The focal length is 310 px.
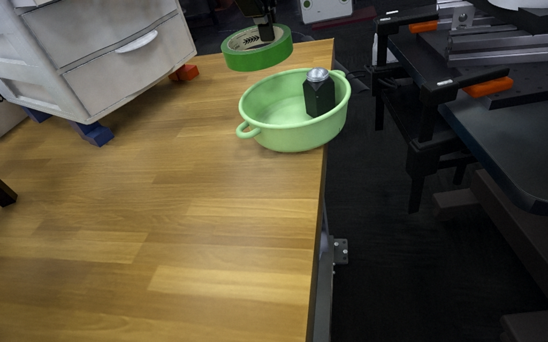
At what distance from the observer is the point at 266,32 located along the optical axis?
443 mm

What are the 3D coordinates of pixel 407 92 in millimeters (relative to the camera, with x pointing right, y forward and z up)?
(274, 631, 161)

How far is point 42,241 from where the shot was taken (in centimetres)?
38.6

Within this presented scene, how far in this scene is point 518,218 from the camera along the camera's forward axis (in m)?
0.850

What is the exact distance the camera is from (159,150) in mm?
487

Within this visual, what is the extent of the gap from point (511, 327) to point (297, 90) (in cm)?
78.1

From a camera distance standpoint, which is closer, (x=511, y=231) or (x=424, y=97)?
(x=424, y=97)

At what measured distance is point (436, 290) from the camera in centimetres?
94.5

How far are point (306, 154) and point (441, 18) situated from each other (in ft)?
1.319

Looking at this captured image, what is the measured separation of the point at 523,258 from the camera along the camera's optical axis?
33.01 inches

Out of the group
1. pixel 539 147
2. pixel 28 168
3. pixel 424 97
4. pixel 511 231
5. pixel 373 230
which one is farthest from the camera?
pixel 373 230

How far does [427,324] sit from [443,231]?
342 mm

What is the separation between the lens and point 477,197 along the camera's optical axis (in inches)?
40.15

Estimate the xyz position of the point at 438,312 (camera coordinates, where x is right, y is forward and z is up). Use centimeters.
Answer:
(48.2, 90.0, -41.4)

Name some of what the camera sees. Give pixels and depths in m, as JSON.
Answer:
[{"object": "green tape roll", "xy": [246, 35], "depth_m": 0.453}, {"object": "black bottle", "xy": [318, 105], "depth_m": 0.434}, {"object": "light green bowl", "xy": [277, 99], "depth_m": 0.502}]

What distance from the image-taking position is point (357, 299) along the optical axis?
3.189 feet

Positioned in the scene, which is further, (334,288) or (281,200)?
(334,288)

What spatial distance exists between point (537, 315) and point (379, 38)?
769 millimetres
